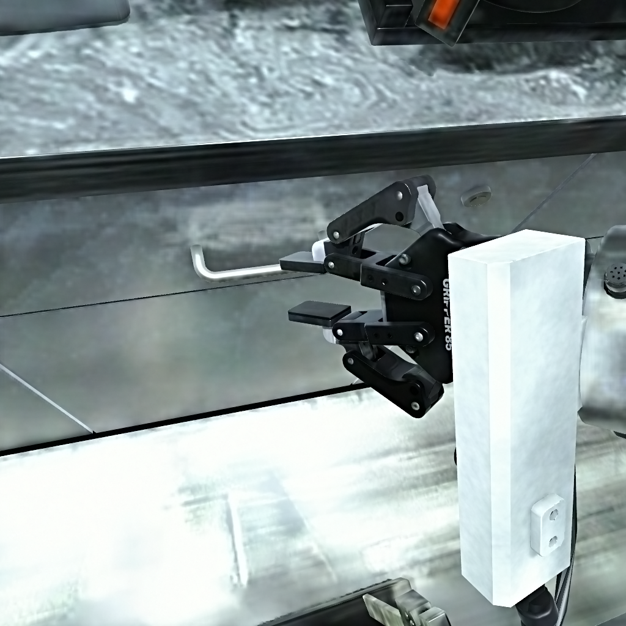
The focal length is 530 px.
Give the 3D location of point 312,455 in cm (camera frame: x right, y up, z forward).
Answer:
(-0.1, -27.5, 103.4)

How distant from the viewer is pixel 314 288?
1.705 ft

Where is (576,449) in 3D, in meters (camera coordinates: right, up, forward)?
(0.562, -0.291, 1.139)

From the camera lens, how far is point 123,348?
56.3 cm

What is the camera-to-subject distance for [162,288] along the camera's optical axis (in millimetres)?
443

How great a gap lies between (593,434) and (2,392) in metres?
1.122

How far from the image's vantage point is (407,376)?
0.304 meters

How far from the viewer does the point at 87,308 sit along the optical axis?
1.468 ft

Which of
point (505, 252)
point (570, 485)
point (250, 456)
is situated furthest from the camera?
point (250, 456)

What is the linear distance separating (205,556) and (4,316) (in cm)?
66.6

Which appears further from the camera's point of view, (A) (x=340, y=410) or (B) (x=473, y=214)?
(A) (x=340, y=410)

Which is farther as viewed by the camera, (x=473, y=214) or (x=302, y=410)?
(x=302, y=410)

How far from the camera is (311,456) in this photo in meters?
1.032

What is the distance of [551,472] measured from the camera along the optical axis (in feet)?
0.612

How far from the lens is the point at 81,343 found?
523 mm

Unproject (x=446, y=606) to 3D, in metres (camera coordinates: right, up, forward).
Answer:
(0.245, -0.539, 0.982)

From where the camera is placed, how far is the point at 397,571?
0.988m

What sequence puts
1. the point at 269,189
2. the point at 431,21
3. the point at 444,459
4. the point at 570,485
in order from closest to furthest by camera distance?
1. the point at 570,485
2. the point at 431,21
3. the point at 269,189
4. the point at 444,459

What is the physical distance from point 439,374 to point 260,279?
224mm

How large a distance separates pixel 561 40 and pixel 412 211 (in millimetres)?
185

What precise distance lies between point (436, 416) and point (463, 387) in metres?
0.972

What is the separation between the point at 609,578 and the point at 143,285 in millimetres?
1101
